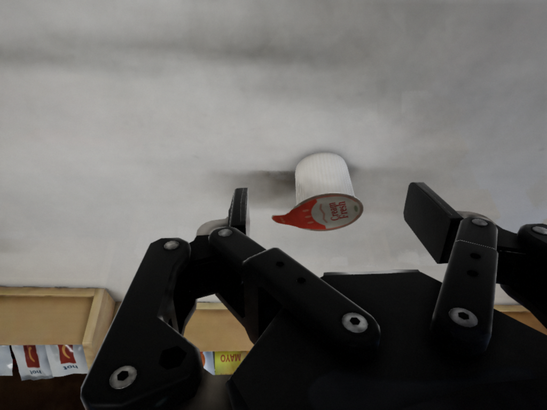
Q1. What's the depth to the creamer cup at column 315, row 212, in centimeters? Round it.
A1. Roughly 16 cm from the viewpoint.

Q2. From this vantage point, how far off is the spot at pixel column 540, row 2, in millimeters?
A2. Around 112 mm.

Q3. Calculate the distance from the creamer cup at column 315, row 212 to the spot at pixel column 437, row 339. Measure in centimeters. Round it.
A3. Straight line: 9 cm.

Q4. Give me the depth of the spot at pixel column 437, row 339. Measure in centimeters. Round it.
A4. Approximately 8 cm.

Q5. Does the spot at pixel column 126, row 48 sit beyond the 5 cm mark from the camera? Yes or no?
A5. Yes.

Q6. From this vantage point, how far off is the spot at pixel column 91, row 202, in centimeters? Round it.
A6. 20 cm from the camera.

